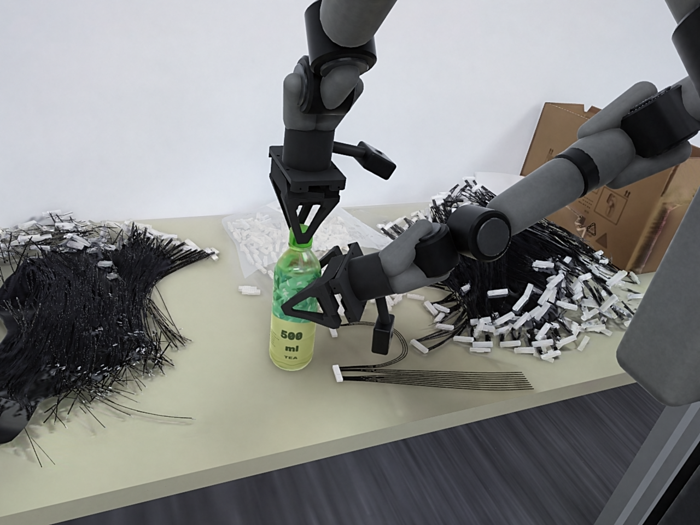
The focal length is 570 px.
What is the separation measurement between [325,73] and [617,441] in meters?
1.70

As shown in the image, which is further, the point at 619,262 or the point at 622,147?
the point at 619,262

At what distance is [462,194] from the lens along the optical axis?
112.0 cm

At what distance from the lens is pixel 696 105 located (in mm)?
691

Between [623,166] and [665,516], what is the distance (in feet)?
1.39

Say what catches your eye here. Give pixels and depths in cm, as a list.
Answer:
- tea bottle (300, 342): 77.0 cm

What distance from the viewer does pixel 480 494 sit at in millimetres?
1556

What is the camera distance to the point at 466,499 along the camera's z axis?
1536 millimetres

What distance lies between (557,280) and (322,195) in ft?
1.52

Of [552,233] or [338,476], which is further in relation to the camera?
[338,476]

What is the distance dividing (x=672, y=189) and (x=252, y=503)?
1192 millimetres

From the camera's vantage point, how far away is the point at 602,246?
121.3 cm

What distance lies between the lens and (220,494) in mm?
1445

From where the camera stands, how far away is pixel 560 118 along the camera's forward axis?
127.7cm

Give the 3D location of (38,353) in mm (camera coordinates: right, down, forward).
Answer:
(-392, 114, 715)

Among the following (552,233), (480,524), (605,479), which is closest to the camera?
(552,233)

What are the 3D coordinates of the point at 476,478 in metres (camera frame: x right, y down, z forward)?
(0.356, 0.608, 1.599)

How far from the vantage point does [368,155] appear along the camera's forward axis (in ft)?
2.20
